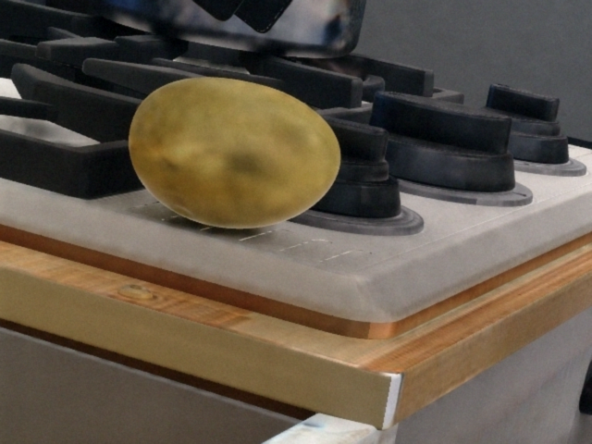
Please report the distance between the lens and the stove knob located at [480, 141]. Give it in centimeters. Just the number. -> 53.7
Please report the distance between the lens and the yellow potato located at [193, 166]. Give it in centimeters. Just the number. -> 41.5
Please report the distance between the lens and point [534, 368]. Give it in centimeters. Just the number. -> 57.0
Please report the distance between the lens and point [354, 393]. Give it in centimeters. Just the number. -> 38.4
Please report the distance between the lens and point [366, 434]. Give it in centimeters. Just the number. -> 37.9
